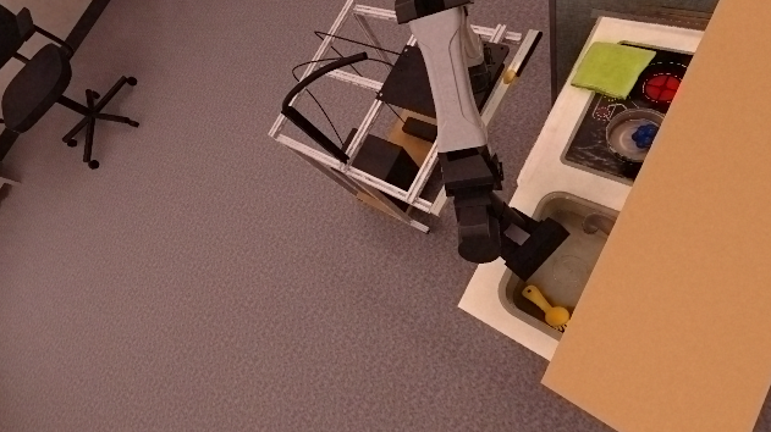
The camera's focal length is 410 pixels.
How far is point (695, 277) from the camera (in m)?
0.30
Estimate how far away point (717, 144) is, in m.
0.32
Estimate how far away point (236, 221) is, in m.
1.92
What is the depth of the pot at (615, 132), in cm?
75.7
